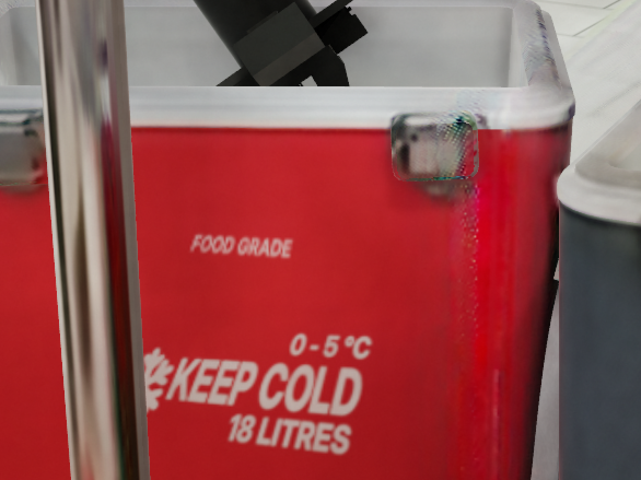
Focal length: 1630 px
Q: Say how far the surface at (551, 39) is from the surface at (42, 168).
A: The direct distance between the surface at (551, 39) and the surface at (42, 168) works out to 31.7 centimetres.
Q: Estimate depth: the surface at (42, 314).
A: Seen from the camera, the surface at (42, 314) lies at a depth of 89.9 centimetres.
Q: Please tell me the depth of the surface at (284, 12) as seen from the camera.
A: From the lens, the surface at (284, 12) is about 89.2 centimetres away.
Q: Please identify which of the surface at (42, 168) and the surface at (637, 196) is nearest the camera.
A: In the depth comparison of the surface at (42, 168) and the surface at (637, 196), the closer one is the surface at (637, 196).
Q: In this picture, how far from the camera is the surface at (526, 232)?
A: In camera coordinates, the surface at (526, 232) has a depth of 86.4 centimetres.
Q: Find the real distance, not the image one, between the surface at (449, 328) and the surface at (284, 12).
A: The segment joining the surface at (449, 328) and the surface at (284, 12) has a length of 19.4 centimetres.
